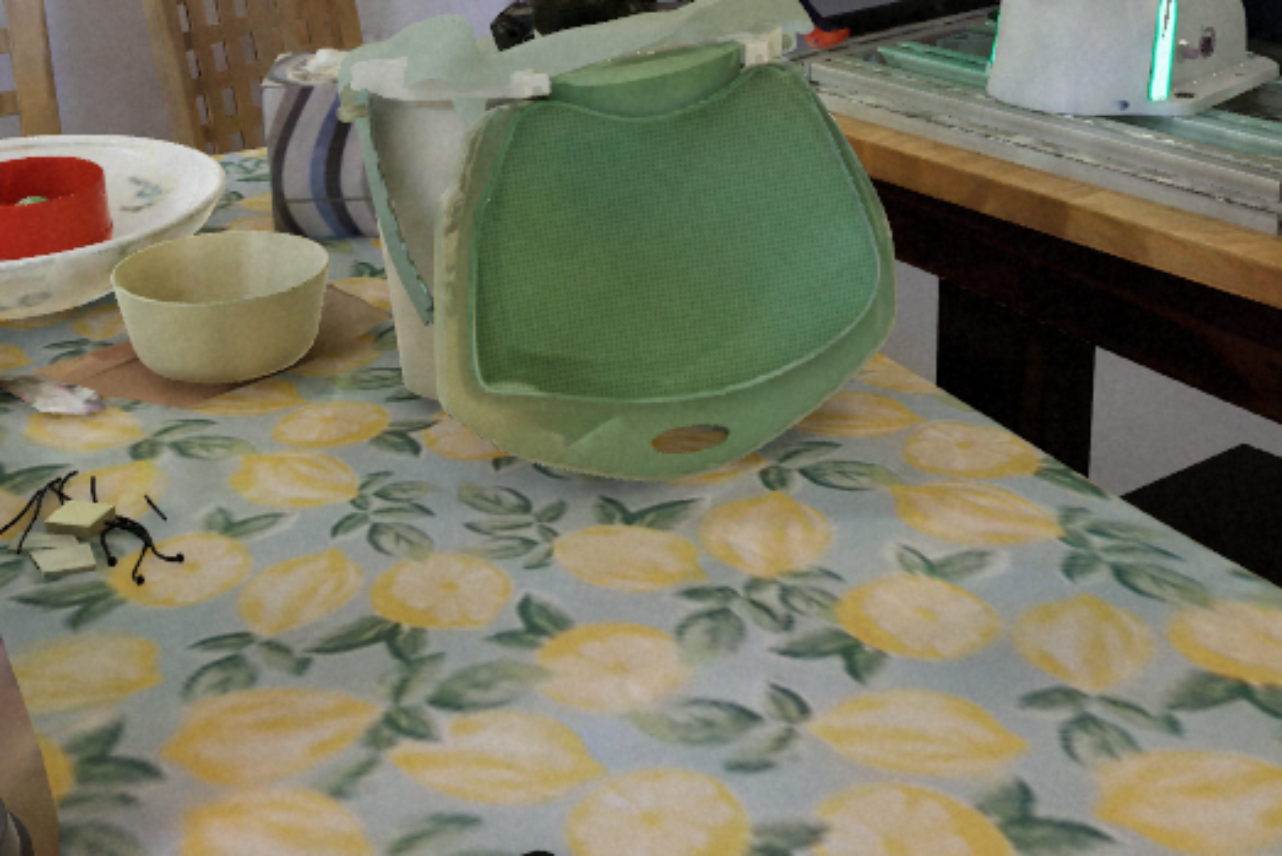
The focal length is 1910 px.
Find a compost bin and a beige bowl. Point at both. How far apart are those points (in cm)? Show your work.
Compost bin: pixel (626, 261), depth ≈ 106.7 cm
Beige bowl: pixel (182, 322), depth ≈ 121.5 cm
Offset across the image ≈ 26.9 cm
Depth offset = 121.5 - 106.7 = 14.8 cm
Total distance = sqrt(offset across the image^2 + depth offset^2) = sqrt(26.9^2 + 14.8^2) = 30.7 cm
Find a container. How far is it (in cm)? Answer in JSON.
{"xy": [439, 52], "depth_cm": 104.5}
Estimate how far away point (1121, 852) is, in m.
0.740
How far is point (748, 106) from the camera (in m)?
1.091
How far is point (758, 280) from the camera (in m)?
1.090
